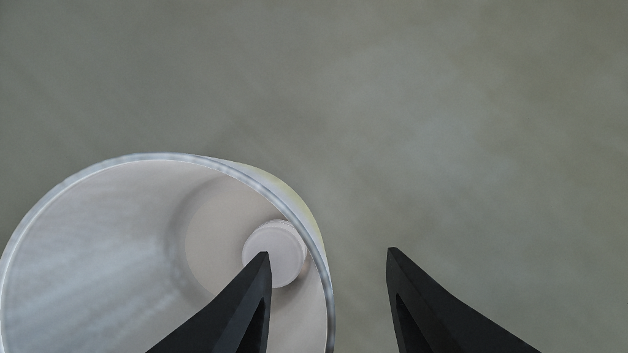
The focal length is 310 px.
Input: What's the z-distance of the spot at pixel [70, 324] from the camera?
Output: 0.106 m
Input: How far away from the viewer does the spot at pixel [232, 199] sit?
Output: 0.164 m
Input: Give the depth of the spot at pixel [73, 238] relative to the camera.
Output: 0.105 m
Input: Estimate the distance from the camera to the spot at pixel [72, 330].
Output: 0.106 m
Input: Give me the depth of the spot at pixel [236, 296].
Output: 0.076 m
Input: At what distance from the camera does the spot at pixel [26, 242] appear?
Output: 0.087 m
